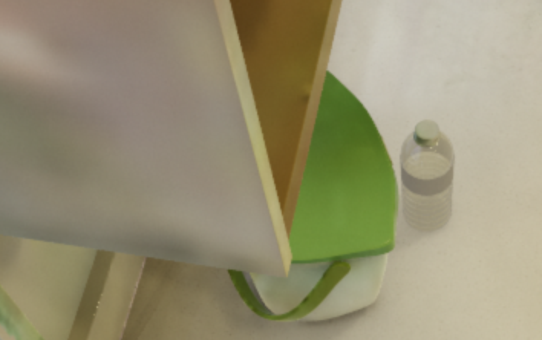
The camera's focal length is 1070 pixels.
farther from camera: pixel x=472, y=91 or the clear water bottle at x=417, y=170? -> Pixel x=472, y=91.
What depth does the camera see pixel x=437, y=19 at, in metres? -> ~1.59 m.
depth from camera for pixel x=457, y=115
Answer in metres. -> ~1.49 m.
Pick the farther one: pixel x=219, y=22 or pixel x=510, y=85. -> Pixel x=510, y=85.
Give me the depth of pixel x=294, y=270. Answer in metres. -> ~1.19 m.
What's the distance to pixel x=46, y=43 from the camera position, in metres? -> ~0.64 m.
